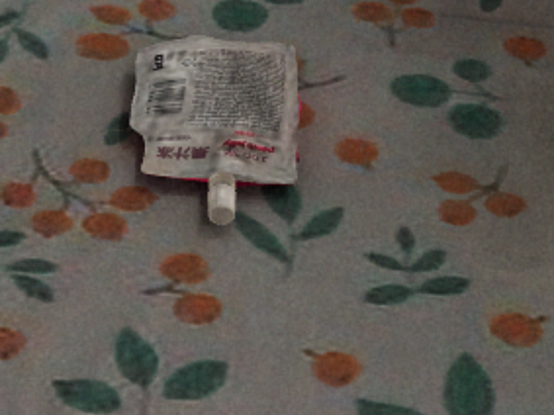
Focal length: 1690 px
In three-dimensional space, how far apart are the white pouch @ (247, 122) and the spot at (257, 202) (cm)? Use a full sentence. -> The white pouch @ (247, 122) and the spot at (257, 202) sit about 4.7 centimeters from each other.
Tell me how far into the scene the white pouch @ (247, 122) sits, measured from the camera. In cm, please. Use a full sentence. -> Seen from the camera, the white pouch @ (247, 122) lies at a depth of 93.7 centimeters.
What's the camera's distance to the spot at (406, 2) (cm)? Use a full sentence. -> The range from the camera to the spot at (406, 2) is 107.1 centimeters.
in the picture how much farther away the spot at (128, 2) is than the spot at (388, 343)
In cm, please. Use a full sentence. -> From the camera, the spot at (128, 2) is more distant than the spot at (388, 343) by 20.0 centimeters.
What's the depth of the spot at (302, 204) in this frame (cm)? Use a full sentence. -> The range from the camera to the spot at (302, 204) is 92.3 centimeters.
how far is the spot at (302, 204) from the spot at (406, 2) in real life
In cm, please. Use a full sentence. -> From the spot at (406, 2) to the spot at (302, 204) it is 20.7 centimeters.
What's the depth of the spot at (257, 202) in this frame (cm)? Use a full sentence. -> From where the picture was taken, the spot at (257, 202) is about 92.2 centimeters away.
